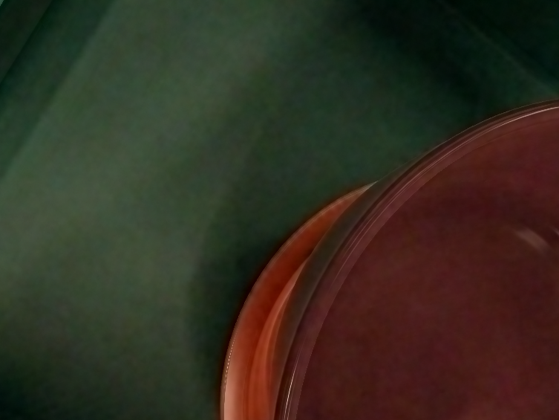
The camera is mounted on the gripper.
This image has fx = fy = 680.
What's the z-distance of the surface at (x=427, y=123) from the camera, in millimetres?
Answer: 292 millimetres
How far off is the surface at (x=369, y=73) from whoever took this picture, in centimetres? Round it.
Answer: 28 centimetres
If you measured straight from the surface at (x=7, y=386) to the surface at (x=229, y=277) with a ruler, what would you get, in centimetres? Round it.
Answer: 9 centimetres
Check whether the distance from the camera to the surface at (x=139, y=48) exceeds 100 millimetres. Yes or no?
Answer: Yes
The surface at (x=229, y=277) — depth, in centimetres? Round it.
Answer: 27 centimetres
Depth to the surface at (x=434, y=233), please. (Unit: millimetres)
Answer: 193 millimetres
